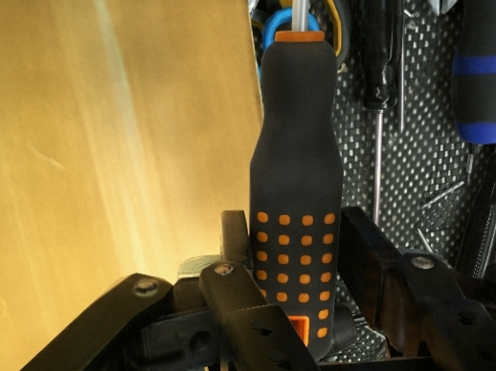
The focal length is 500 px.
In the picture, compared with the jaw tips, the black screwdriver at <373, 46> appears higher.
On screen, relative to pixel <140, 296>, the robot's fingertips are higher.
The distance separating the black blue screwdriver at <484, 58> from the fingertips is 20.3 centimetres.
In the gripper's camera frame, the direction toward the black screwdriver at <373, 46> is up.
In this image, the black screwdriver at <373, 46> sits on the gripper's right.
